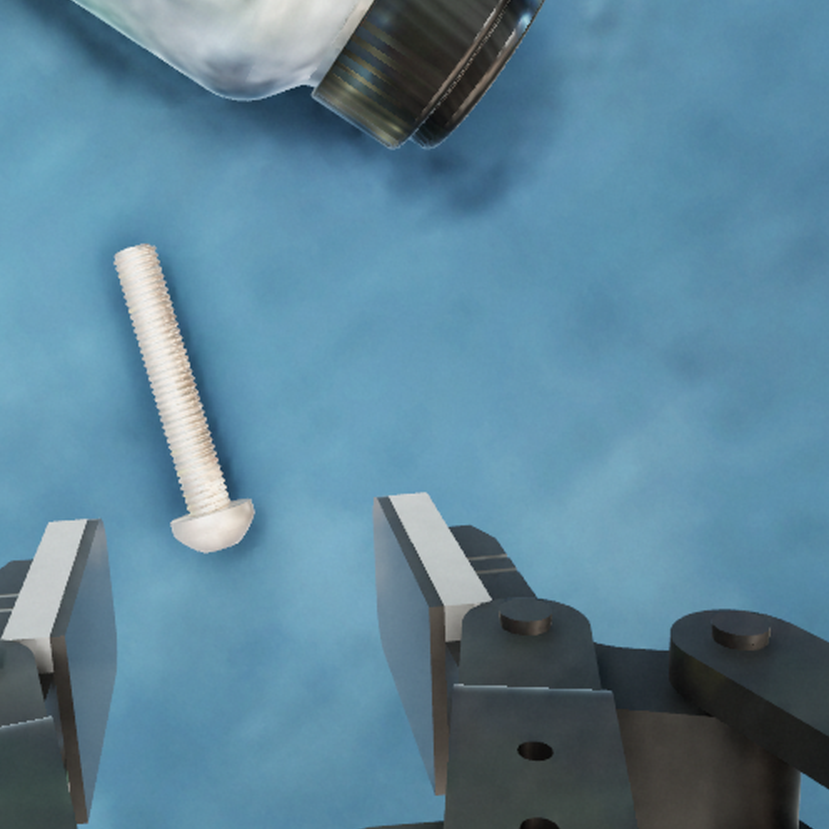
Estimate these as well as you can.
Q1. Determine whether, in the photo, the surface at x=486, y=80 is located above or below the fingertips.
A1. above

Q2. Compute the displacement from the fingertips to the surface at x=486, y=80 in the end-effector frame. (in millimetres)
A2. right: 36, up: 64 and forward: 36

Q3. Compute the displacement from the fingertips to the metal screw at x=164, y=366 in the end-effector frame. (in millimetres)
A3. left: 12, up: 17 and forward: 56

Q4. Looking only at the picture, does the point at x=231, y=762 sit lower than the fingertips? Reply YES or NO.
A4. YES

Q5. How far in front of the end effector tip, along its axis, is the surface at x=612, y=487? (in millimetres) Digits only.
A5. 66

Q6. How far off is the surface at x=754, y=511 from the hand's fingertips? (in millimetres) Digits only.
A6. 120

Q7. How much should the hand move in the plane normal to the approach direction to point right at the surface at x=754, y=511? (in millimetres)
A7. right: 99 and down: 14

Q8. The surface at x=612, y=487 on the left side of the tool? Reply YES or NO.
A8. NO

